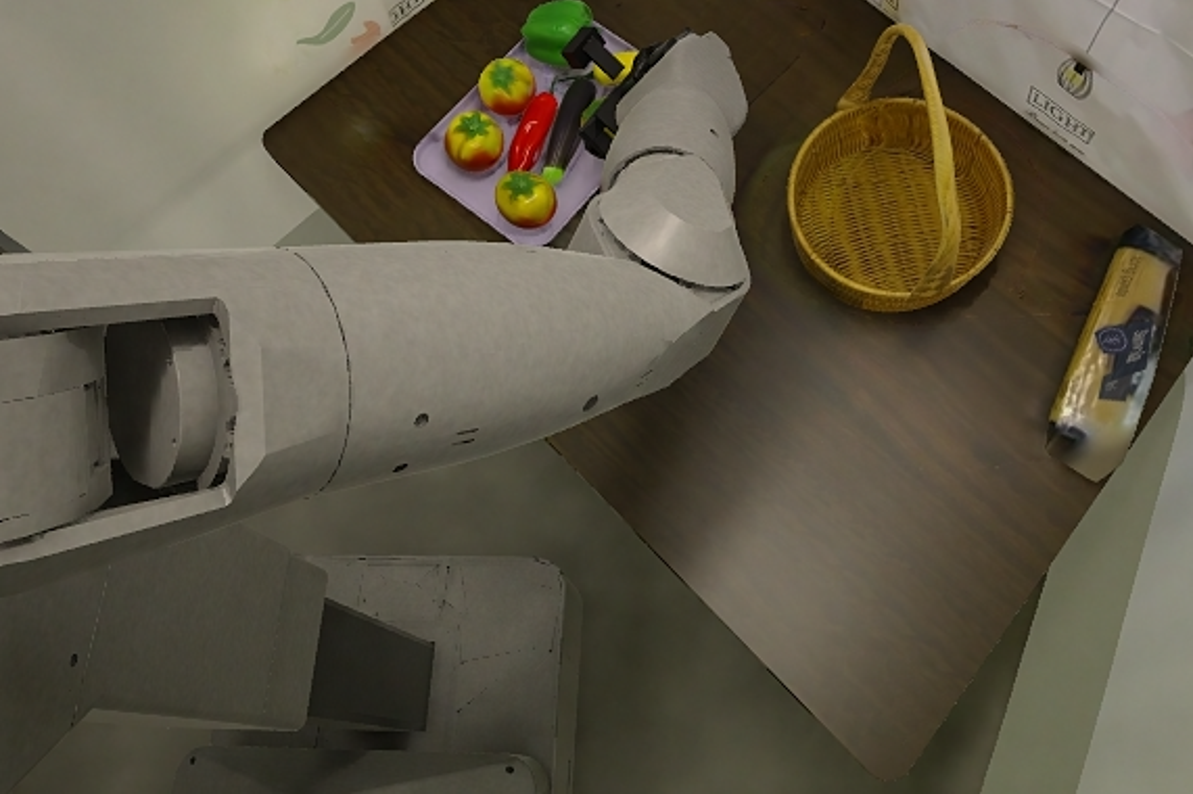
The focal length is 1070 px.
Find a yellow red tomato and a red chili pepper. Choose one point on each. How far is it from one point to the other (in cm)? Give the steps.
Yellow red tomato: pixel (477, 130), depth ≈ 128.0 cm
Red chili pepper: pixel (531, 141), depth ≈ 130.1 cm
Offset across the image ≈ 6.3 cm
Depth offset = 130.1 - 128.0 = 2.1 cm
Distance = √(offset across the image² + depth offset²) = √(6.3² + 2.1²) = 6.6 cm
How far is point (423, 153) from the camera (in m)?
1.34
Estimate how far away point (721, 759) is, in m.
1.72
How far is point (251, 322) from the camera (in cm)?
41.7
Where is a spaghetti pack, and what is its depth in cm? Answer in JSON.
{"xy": [1100, 398], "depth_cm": 114.0}
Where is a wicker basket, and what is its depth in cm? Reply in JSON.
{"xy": [878, 191], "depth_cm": 127.3}
